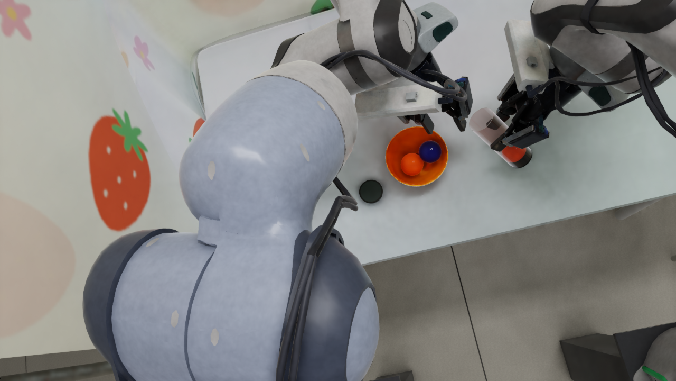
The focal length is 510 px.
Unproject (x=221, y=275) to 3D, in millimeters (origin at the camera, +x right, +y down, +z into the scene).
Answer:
(-76, 55, 331)

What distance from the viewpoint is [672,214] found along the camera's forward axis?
153.8cm

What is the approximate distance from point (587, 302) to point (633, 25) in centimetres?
128.5

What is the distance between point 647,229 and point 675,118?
755 millimetres

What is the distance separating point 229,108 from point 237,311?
0.143 m

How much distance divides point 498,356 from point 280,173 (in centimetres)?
141.6

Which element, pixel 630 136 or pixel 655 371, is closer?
pixel 655 371

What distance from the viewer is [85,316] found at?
0.357m

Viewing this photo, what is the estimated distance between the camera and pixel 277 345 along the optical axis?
0.309m

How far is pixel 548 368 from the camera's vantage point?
4.962 ft

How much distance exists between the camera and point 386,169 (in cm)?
100.2

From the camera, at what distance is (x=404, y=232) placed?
967 mm

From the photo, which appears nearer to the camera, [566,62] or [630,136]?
[566,62]

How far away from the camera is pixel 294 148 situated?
0.353 m

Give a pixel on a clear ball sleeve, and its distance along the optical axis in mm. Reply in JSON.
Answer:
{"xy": [493, 125], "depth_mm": 835}

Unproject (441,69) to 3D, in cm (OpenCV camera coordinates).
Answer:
(21.0, -24.4, 102.6)

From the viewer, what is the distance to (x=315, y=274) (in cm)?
32.0

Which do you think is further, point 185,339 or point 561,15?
point 561,15
